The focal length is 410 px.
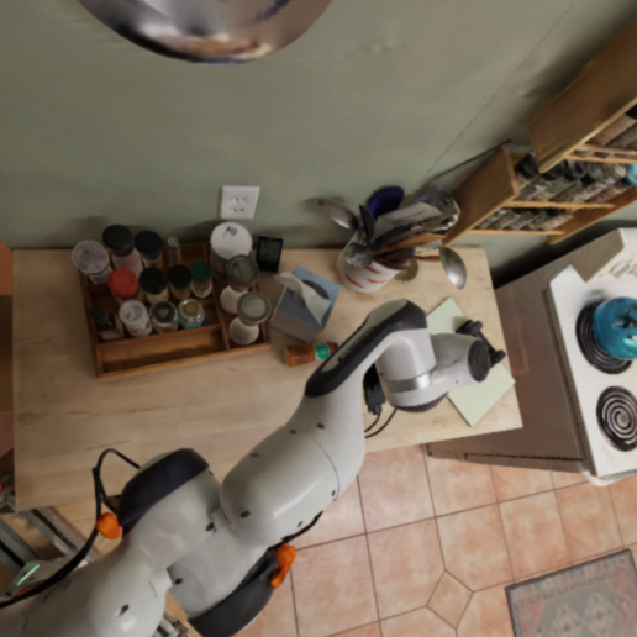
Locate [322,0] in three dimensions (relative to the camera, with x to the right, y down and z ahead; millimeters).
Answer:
(4, -310, 428)

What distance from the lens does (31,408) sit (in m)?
0.82

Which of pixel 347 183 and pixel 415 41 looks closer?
pixel 415 41

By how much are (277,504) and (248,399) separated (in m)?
0.54

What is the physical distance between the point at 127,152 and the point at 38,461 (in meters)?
0.61

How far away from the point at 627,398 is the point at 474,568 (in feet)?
3.88

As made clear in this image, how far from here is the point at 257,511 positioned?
40.6 centimetres

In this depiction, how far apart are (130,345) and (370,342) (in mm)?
578

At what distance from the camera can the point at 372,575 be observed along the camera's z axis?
176.9 centimetres

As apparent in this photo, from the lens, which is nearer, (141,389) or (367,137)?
(367,137)

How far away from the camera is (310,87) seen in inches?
23.16

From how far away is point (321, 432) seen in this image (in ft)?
1.57

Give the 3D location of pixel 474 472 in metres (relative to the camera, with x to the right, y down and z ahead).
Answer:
(0.791, 0.785, 2.039)

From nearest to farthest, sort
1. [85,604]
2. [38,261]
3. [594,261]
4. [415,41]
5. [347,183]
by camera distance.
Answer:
[85,604] → [415,41] → [347,183] → [38,261] → [594,261]

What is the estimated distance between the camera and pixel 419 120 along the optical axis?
68.3 cm

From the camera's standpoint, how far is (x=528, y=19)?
53.2cm

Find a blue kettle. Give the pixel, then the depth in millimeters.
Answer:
(620, 335), 1186 millimeters

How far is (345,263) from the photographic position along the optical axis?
1022mm

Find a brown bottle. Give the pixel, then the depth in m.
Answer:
[298,352], 0.948 m
